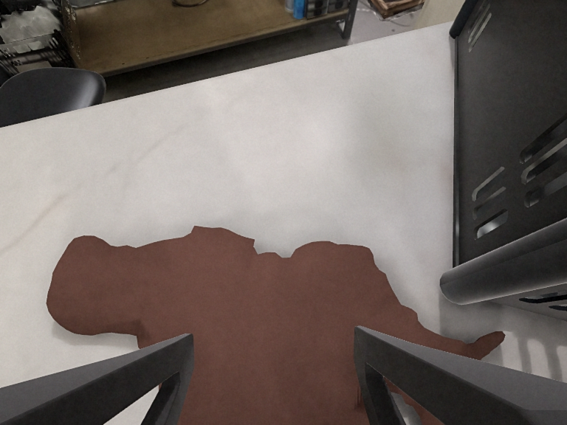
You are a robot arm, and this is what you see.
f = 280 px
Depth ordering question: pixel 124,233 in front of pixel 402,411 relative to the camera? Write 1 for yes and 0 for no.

0

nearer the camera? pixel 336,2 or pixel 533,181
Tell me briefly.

Looking at pixel 336,2 and pixel 533,181, the camera sits closer to pixel 533,181.

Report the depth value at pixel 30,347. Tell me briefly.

From the viewpoint of this photo, pixel 30,347 is 6.3 inches away.

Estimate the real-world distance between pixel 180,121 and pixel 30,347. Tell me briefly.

The segment joining pixel 180,121 and pixel 30,347 has a length of 7.2 inches.

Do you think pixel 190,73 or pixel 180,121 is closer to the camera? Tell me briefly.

For pixel 190,73 versus pixel 180,121, closer to the camera is pixel 180,121.

